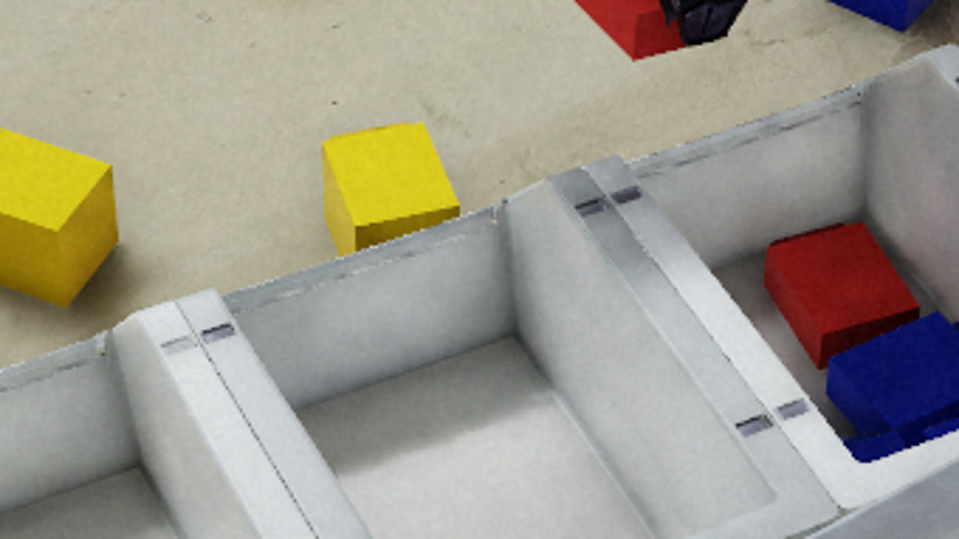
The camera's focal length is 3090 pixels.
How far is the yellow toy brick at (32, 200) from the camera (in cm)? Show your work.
Physical span ≈ 4.5 cm
Edge pixels: (3, 287), (51, 144)
Apparent span = √((51 − 3)² + (287 − 144)²) = 151 px
Distance from the camera = focal length × physical span / apparent span = 3090 × 4.5 / 151 = 92.1 cm
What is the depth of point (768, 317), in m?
0.918
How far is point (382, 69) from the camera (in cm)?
100.3
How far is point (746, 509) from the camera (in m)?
0.788
